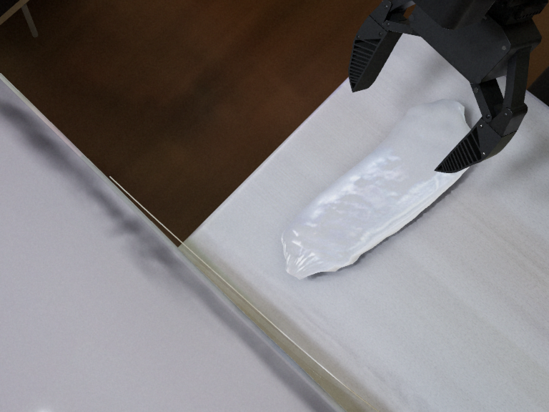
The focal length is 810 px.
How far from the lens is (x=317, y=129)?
0.83 meters

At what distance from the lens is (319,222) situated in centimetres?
75.7

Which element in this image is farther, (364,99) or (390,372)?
(364,99)

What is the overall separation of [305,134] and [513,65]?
286 mm

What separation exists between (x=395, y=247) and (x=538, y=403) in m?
0.19

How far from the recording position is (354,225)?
29.72 inches

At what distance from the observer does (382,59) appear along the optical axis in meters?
0.67

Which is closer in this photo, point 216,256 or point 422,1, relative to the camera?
point 422,1

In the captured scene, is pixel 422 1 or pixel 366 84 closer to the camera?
pixel 422 1

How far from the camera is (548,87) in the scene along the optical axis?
1.24 meters

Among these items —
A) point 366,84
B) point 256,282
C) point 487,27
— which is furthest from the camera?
point 256,282

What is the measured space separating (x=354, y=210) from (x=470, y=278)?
0.13 m

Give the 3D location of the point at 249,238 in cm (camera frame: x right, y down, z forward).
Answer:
(-2.5, 3.2, 80.6)

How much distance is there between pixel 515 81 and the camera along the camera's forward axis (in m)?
0.59

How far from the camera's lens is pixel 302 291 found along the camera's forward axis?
78.4cm

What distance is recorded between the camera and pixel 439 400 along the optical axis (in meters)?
0.74

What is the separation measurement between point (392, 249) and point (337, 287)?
6.5 centimetres

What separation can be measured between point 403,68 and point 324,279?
0.24 meters

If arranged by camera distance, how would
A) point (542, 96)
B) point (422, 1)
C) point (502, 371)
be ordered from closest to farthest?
point (422, 1) < point (502, 371) < point (542, 96)

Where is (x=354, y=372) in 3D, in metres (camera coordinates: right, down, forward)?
(0.074, 0.155, 0.756)

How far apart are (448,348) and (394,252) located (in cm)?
10.4

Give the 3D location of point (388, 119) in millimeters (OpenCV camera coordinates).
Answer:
(116, -89, 828)

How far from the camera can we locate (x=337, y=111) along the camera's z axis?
0.84 m
